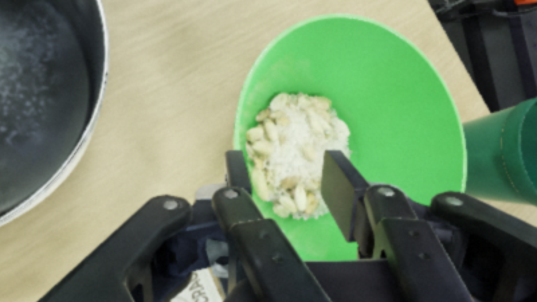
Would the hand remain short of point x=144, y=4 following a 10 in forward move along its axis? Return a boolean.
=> false
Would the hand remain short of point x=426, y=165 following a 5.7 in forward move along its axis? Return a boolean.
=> false
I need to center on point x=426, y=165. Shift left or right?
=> right
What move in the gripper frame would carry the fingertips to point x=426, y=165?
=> 115 mm to the right / 40 mm down / 89 mm forward
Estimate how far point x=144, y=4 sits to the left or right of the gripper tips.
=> 73 mm to the left
